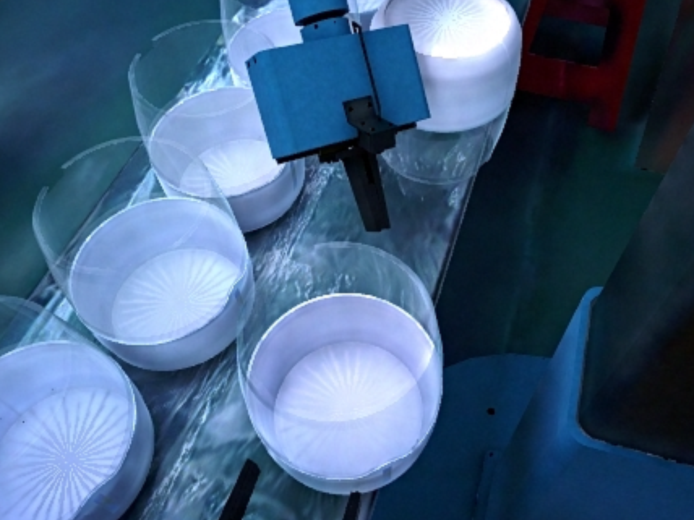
Give the depth of point [595, 310] relative to the camera.
a) 21 centimeters
b) 52 centimeters
c) 80 centimeters
d) 33 centimeters
=> b
Tell me the distance between the camera and the rounded container @ [145, 203].
a) 20 centimeters
b) 63 centimeters
c) 36 centimeters
=> b
What is the distance between point [595, 310] and point [480, 373], measured point to point?
a) 60 centimeters
b) 87 centimeters
=> a
If I'm looking through this camera, how far away is point [480, 373]?
a) 110 centimeters
b) 52 centimeters
c) 11 centimeters
d) 24 centimeters
=> a
Which one is farther, camera-wise: point [471, 217] or point [605, 420]?
a) point [605, 420]
b) point [471, 217]
=> b
